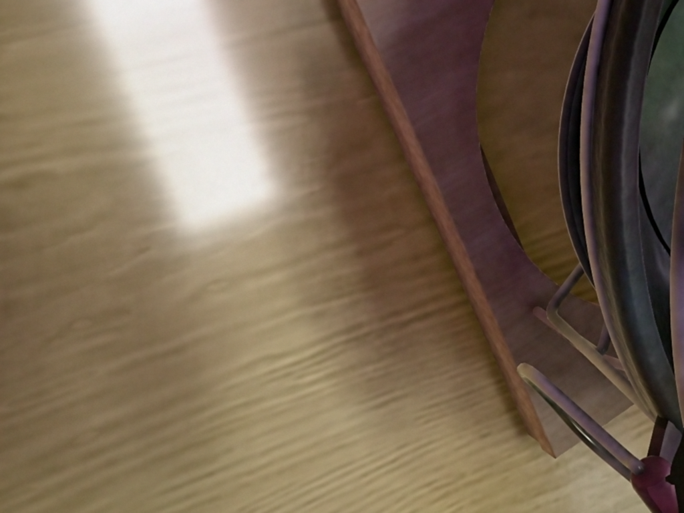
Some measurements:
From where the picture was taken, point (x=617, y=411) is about 0.336 metres away.
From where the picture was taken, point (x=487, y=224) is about 0.299 metres away.
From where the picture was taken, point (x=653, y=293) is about 0.237 metres away.
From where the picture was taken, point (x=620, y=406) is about 0.336 metres away.
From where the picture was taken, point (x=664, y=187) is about 0.246 metres away.
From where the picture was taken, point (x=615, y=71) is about 0.162 metres away.
